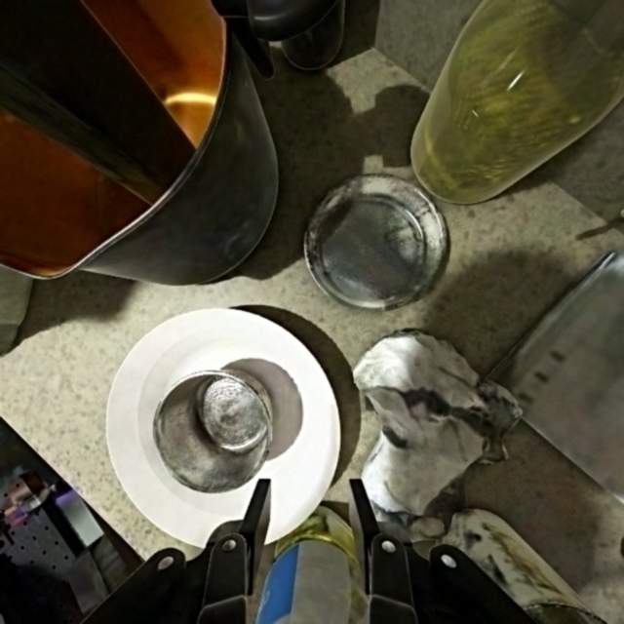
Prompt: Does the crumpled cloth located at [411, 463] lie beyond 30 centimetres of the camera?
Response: No.

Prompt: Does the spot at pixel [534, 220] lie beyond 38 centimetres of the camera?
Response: No.

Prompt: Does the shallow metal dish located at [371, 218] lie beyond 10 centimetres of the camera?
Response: Yes.

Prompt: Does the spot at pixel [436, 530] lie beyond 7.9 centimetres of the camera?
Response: Yes.

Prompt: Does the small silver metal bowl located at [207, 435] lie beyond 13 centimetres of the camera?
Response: Yes.

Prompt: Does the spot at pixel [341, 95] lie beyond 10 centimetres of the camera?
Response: Yes.

